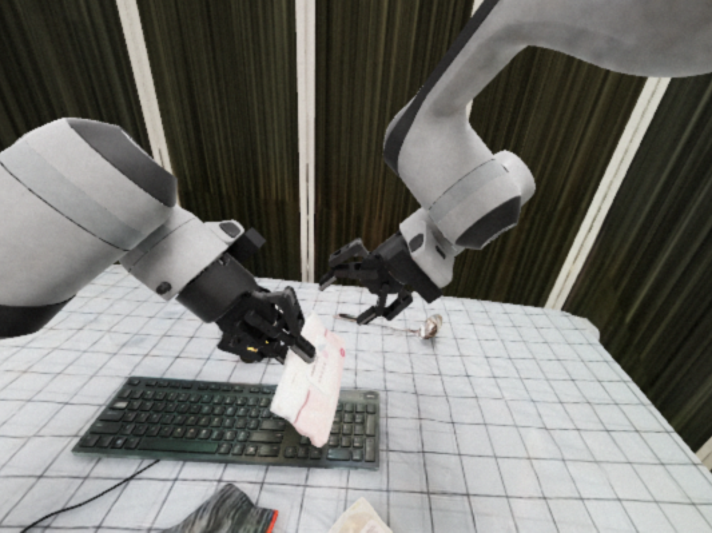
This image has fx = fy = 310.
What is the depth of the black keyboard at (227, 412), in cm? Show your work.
True size ≈ 13.3 cm
Edges: (224, 463), (229, 382)
Size in the image = √((229 − 224)² + (463 − 382)²) = 81 px
Depth = focal length × true size ÷ size in the image = 310 × 13.3 ÷ 81 = 50.9 cm
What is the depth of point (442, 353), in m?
0.697
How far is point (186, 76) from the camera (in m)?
0.972
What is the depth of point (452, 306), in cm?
86.6
